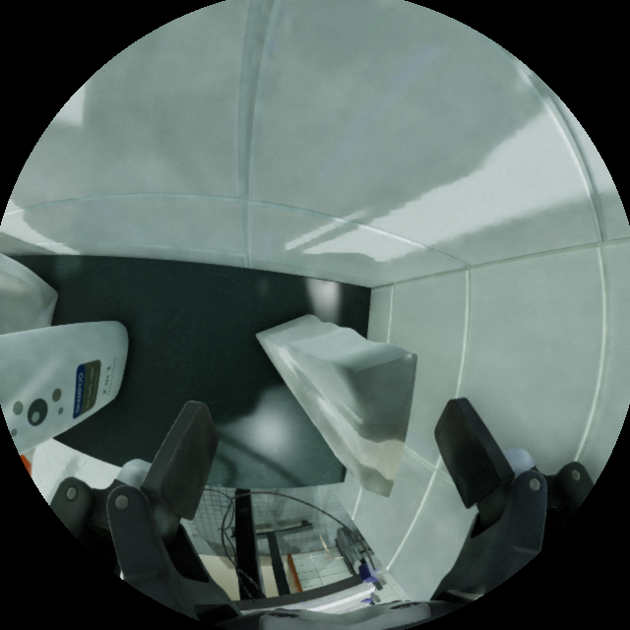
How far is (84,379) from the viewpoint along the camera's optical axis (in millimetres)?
80

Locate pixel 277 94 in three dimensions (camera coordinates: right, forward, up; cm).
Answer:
(-0.7, 2.5, 3.8)

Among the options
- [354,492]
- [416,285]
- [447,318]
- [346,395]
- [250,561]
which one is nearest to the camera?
[346,395]

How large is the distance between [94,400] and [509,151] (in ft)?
0.73

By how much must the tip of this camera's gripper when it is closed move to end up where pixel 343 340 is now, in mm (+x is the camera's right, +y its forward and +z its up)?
(6, 5, 24)

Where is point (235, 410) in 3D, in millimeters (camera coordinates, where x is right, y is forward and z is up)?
(-66, 169, -80)

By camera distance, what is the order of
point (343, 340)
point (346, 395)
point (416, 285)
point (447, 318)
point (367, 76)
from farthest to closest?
point (416, 285)
point (447, 318)
point (343, 340)
point (346, 395)
point (367, 76)

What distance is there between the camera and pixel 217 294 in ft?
0.55

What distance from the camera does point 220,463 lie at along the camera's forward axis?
162mm

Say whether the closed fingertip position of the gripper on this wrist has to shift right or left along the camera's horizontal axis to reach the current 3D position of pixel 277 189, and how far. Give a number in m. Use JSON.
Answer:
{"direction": "left", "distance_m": 0.016}

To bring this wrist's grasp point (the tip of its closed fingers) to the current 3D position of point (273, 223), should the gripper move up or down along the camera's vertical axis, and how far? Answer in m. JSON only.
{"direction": "up", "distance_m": 0.071}

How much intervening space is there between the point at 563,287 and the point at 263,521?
69.29 inches

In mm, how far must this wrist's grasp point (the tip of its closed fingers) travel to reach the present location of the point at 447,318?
84

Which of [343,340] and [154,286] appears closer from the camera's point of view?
[343,340]

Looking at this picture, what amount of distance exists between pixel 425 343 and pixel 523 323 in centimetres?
6.7

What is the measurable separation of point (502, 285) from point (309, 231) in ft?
0.31

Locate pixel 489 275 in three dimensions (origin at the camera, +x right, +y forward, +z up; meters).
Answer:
(0.087, 0.087, 0.020)

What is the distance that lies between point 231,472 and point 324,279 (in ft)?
0.65

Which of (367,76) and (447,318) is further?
(447,318)

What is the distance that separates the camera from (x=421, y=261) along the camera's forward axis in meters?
0.11

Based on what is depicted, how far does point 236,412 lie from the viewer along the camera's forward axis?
16.9cm

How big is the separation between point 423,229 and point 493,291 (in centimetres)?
5.2

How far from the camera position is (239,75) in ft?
0.07

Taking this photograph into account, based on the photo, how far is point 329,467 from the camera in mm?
192

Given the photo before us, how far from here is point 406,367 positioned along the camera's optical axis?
58 mm

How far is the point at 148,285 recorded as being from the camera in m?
0.15

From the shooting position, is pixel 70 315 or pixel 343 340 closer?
pixel 343 340
